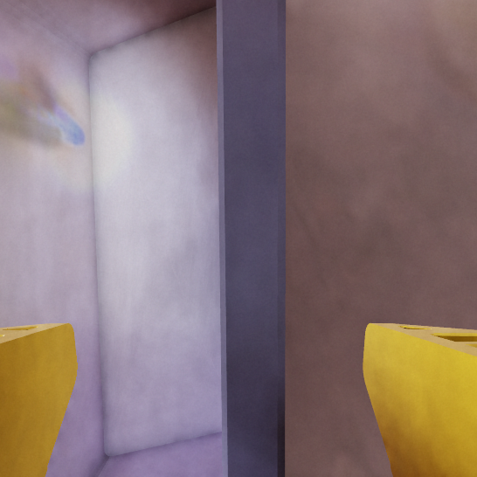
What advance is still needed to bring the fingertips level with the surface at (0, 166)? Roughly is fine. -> Roughly 14 cm ahead of the tips.
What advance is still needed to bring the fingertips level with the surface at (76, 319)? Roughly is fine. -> Roughly 18 cm ahead of the tips.
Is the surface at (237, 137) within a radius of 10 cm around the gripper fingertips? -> Yes.
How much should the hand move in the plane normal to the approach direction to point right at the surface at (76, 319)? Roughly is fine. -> Shift 11 cm to the left and 9 cm down.
